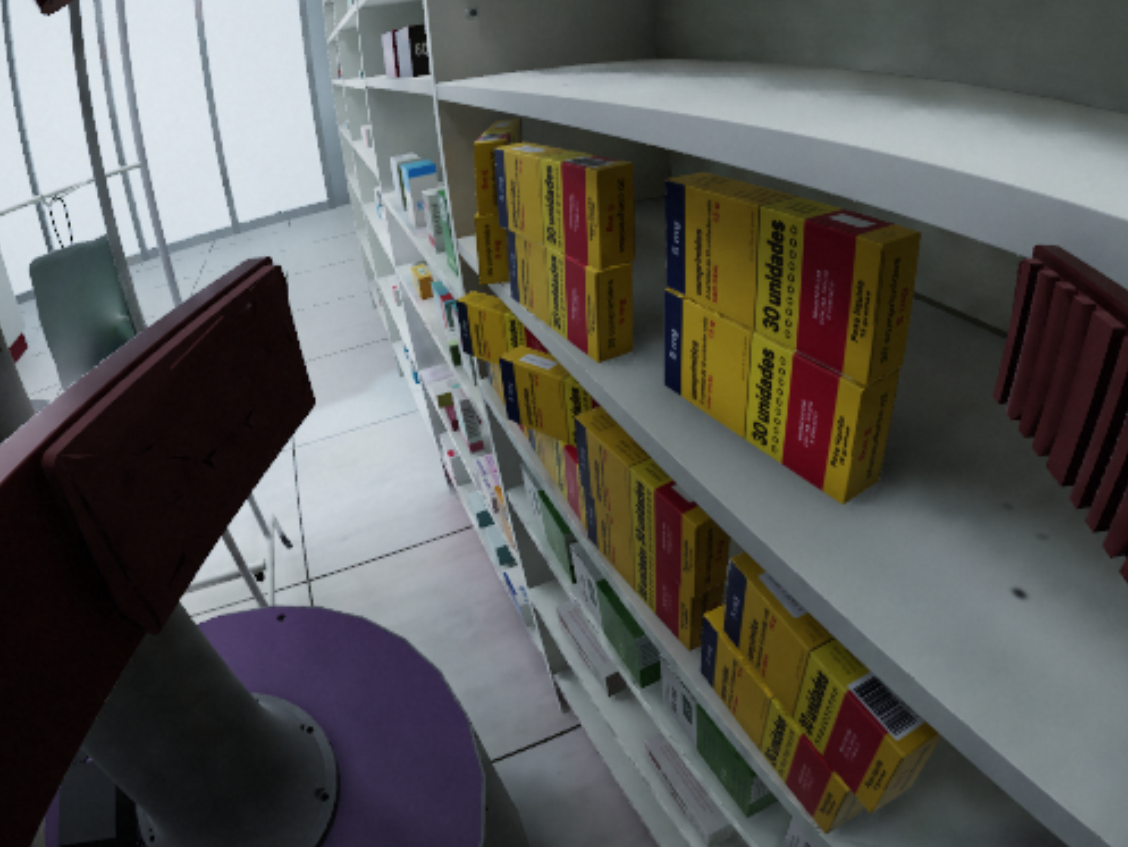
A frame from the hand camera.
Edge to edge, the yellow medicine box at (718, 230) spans six centimetres.
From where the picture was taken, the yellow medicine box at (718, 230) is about twenty-seven centimetres away.
